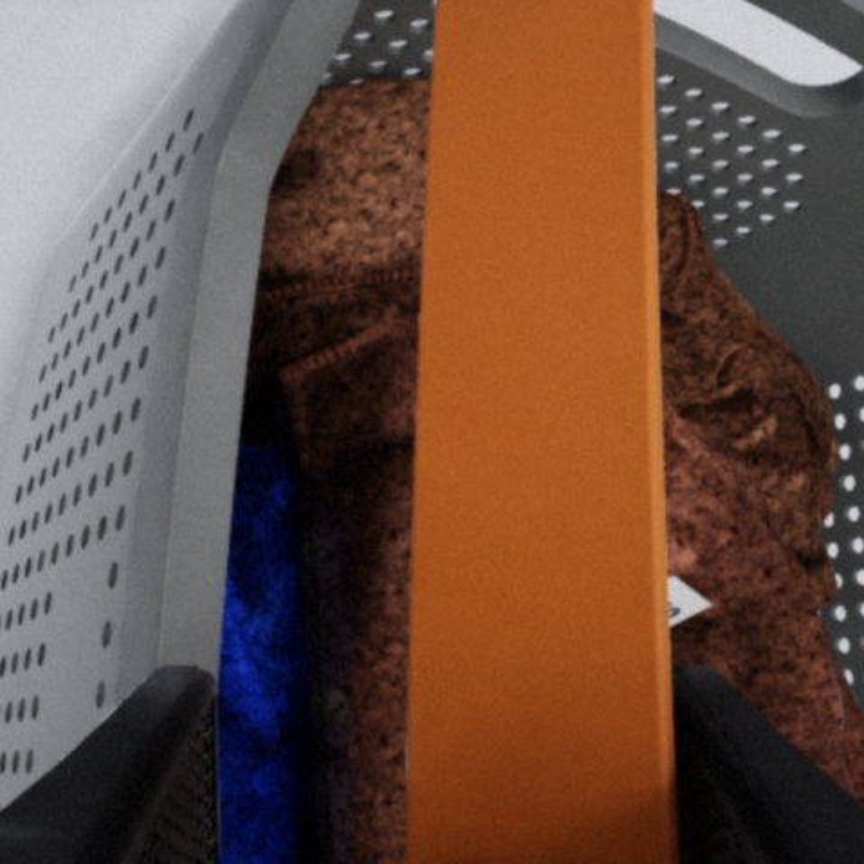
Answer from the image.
[request] How far in the gripper's pointing direction does the point at (612, 22) lie beyond the fingertips?
[reply] 2.9 cm
[request] hmm, the point at (612, 22)... left of my hand or right?
[reply] right
[request] Please report the distance between the fingertips and the point at (484, 271).
[reply] 4.9 cm
[request] Which vertical adjustment, up or down in the camera picture, aims the jaws straight at the point at (612, 22)?
[reply] up
